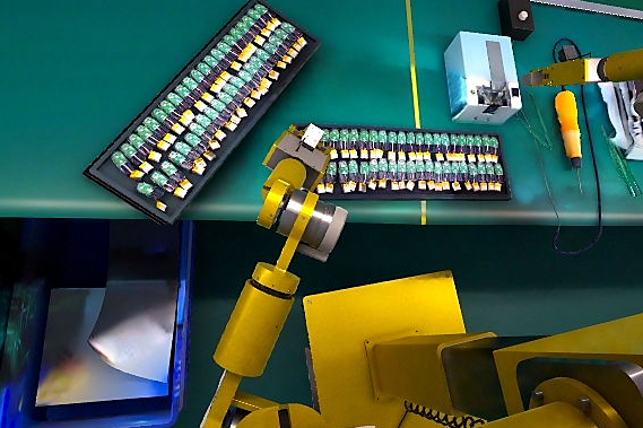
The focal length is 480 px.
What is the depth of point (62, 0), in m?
0.933
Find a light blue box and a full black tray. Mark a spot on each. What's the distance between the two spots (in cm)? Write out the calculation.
Light blue box: pixel (483, 89), depth ~ 104.8 cm
Full black tray: pixel (248, 122), depth ~ 91.8 cm
Difference across the image ~ 49.0 cm
Depth difference = 104.8 - 91.8 = 13.0 cm
Distance = sqrt(difference across the image**2 + depth difference**2) = sqrt(49.0**2 + 13.0**2) = 50.7 cm
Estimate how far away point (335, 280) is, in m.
1.755
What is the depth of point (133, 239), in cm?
132.0
